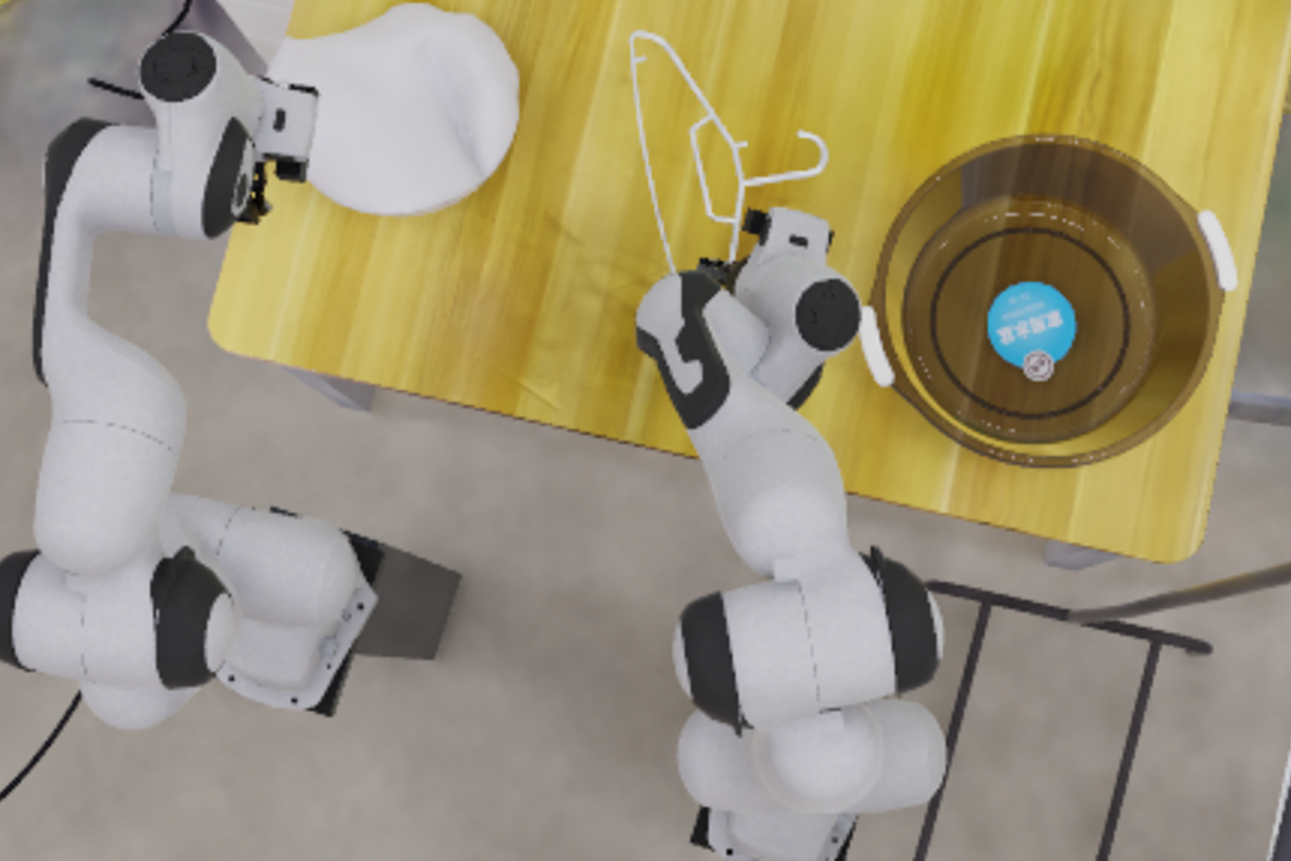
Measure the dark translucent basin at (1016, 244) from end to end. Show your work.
Real size ~ 37.1 cm
Edge pixels: (892, 224), (1200, 378)
Apparent size = sqrt((1200 - 892)**2 + (378 - 224)**2) = 344 px
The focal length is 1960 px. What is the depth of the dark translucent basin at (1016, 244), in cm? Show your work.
Depth = focal length * real size / apparent size = 1960 * 37.1 / 344 = 211.4 cm
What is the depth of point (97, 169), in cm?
173.1
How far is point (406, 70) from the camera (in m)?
2.383
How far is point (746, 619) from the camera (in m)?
1.578
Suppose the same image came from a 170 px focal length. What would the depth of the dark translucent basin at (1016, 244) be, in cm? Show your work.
Depth = focal length * real size / apparent size = 170 * 37.1 / 344 = 18.3 cm
